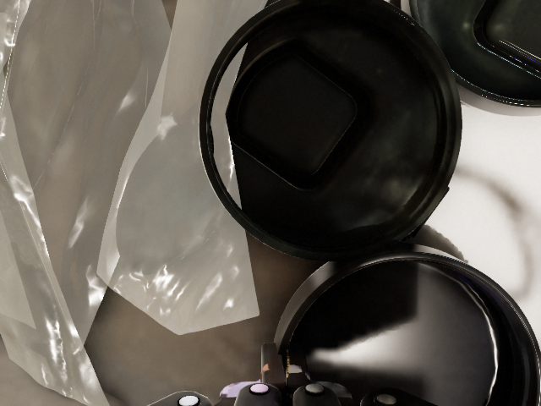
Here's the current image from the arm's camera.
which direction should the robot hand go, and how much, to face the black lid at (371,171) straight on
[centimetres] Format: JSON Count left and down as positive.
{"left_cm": -3.5, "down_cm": -7.5}
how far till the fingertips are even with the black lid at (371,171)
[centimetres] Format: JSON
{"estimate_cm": 0.8}
